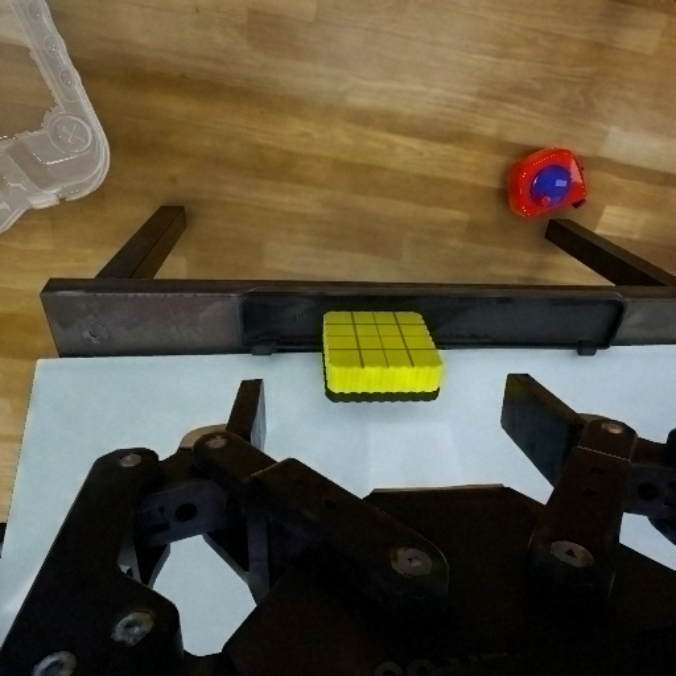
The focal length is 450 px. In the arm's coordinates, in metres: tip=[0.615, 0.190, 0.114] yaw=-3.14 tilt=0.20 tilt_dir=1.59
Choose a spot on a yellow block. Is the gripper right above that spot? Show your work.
Yellow block: at (404, 343)
Where the gripper would land: (358, 300)
Offset right in the image ≈ 0.019 m
Offset up in the image ≈ -0.007 m
Image right, in the arm's axes = (cos(yaw), sin(yaw)) = (cos(-3.14), sin(-3.14)) = (-1.000, -0.002)
Image up, in the arm's axes = (-sin(yaw), cos(yaw)) = (0.002, -1.000)
Move = offset right * image right + offset up * image up = 0.019 * (-1.000, -0.002) + (-0.007) * (0.002, -1.000) = (-0.019, 0.007) m
Goal = tip + move = (0.615, 0.190) + (-0.019, 0.007) = (0.596, 0.197) m
Distance to move = sqrt((-0.019)^2 + 0.007^2) = 0.02025 m
Lined up (within 0.02 m)? 0.02025 >= 0.02, so no
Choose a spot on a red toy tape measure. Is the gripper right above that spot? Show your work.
Red toy tape measure: at (534, 176)
Where the gripper would land: (358, 300)
Offset right in the image ≈ 0.167 m
Offset up in the image ≈ 0.029 m
Image right, in the arm's axes = (cos(yaw), sin(yaw)) = (cos(-3.14), sin(-3.14)) = (-1.000, -0.002)
Image up, in the arm's axes = (-sin(yaw), cos(yaw)) = (0.002, -1.000)
Move = offset right * image right + offset up * image up = 0.167 * (-1.000, -0.002) + 0.029 * (0.002, -1.000) = (-0.167, -0.029) m
Goal = tip + move = (0.615, 0.190) + (-0.167, -0.029) = (0.448, 0.161) m
Distance to move = sqrt((-0.167)^2 + (-0.029)^2) = 0.169 m
Lined up (within 0.02 m)? 0.169 >= 0.02, so no
